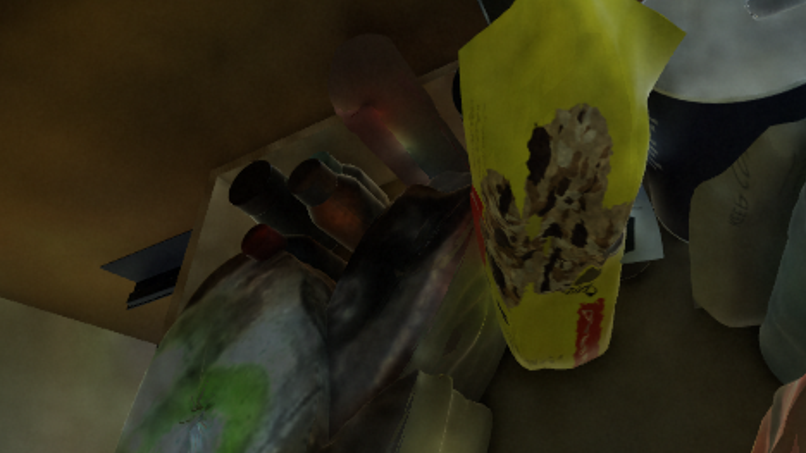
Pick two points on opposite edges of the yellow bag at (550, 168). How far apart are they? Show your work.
Real span ≈ 6.4 cm
Endpoints: (467, 147), (638, 190)
Span in pixels = sqrt((638 - 467)^2 + (190 - 147)^2) = 176 px
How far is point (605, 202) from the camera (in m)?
0.161
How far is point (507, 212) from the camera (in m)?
0.172
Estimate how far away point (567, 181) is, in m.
0.157
